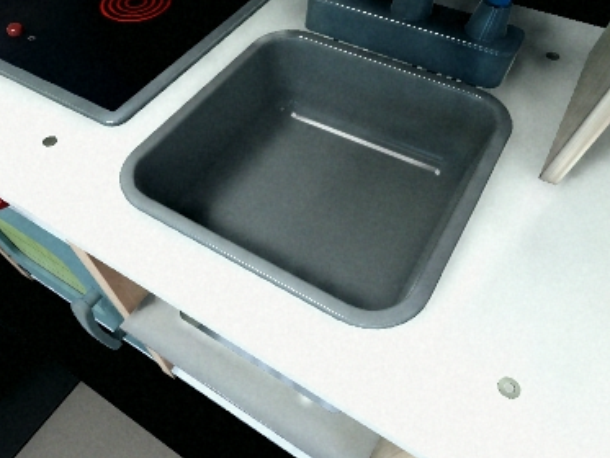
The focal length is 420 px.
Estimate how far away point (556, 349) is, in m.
0.163
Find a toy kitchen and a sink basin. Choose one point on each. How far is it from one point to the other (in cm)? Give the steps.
Toy kitchen: pixel (591, 167), depth ≈ 21.1 cm
Sink basin: pixel (342, 159), depth ≈ 29.4 cm
Difference across the image ≈ 11.2 cm
Depth difference = 29.4 - 21.1 = 8.3 cm
Distance = √(difference across the image² + depth difference²) = √(11.2² + 8.3²) = 13.9 cm
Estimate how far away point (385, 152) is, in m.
0.291
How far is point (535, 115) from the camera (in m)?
0.232
